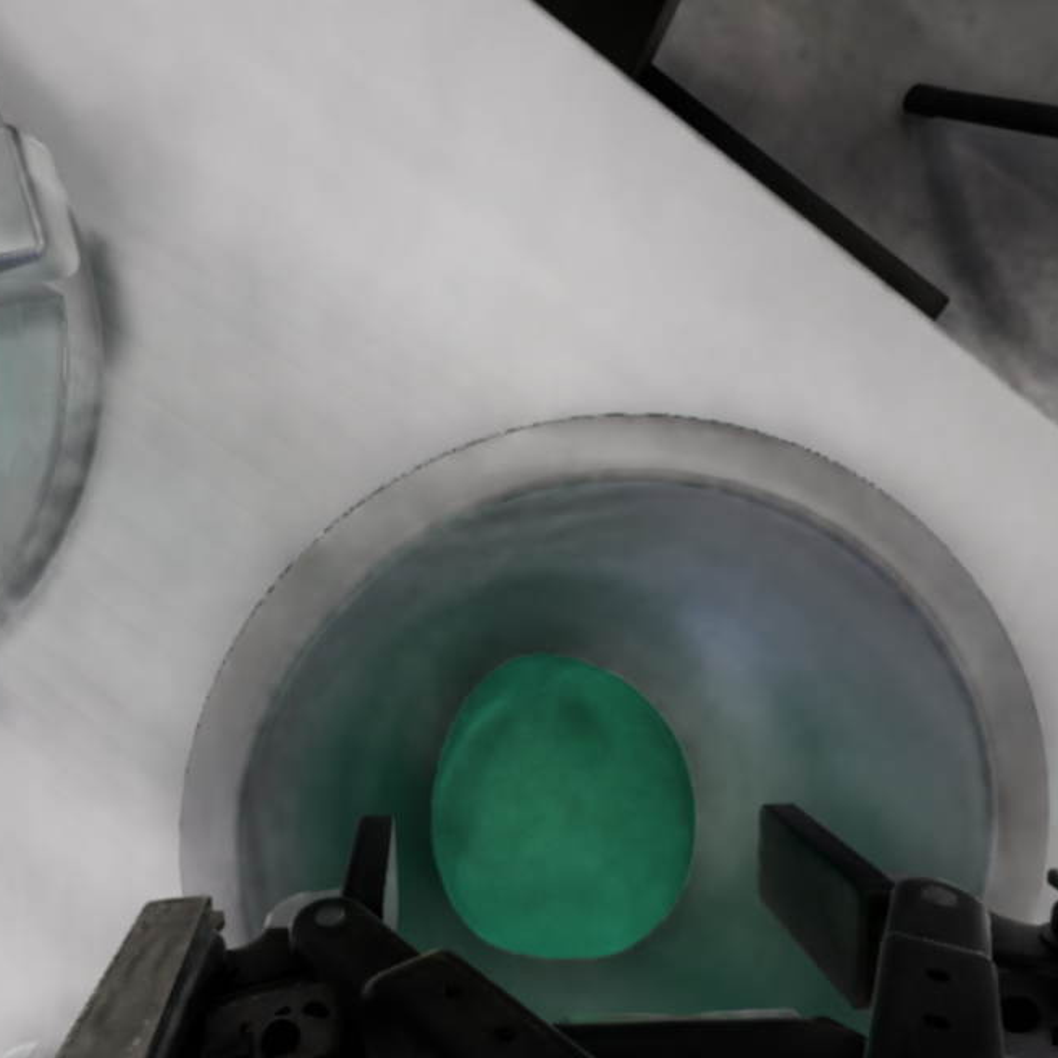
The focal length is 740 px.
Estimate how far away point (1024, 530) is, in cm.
13.6
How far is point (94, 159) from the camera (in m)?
0.125
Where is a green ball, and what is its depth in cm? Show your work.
Pixel: (582, 792)
Endpoints: (563, 654), (563, 959)
Size in the image = 959 - 654 = 305 px
Physical size ≈ 6.5 cm
Distance from the camera = focal length · physical size / size in the image = 740 · 6.5 / 305 = 15.8 cm
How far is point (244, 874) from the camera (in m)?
0.143
